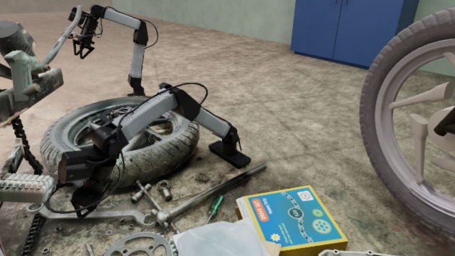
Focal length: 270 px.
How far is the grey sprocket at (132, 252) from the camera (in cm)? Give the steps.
Actual size ≈ 18.3 cm
Edges: (102, 252), (173, 252)
Size in pixels = 173 − 102 = 71 px
Distance from the camera = focal length × actual size ÷ size in pixels = 270 × 18.3 ÷ 71 = 69.6 cm
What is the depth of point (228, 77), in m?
2.171
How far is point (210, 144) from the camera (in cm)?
119.2
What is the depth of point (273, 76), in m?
2.226
